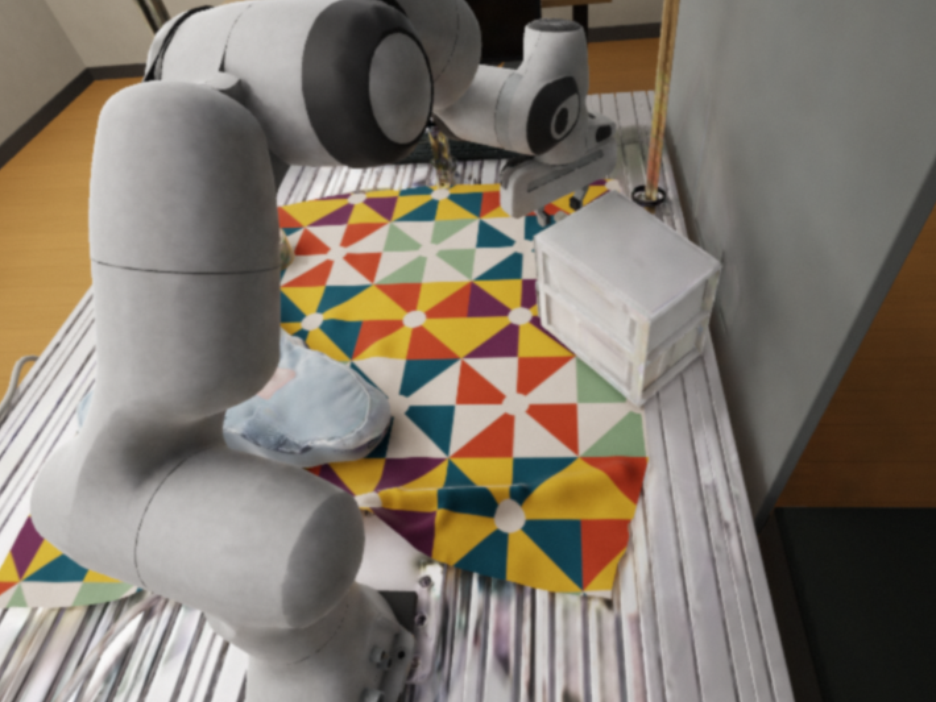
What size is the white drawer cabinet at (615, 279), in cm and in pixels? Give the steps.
Actual size ≈ 31.7 cm
Edge pixels: (551, 225), (701, 353)
Size in pixels = √((701 - 551)² + (353 - 225)²) = 197 px
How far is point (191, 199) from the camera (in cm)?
34.1
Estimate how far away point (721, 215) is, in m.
1.02
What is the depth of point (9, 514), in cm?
89.2
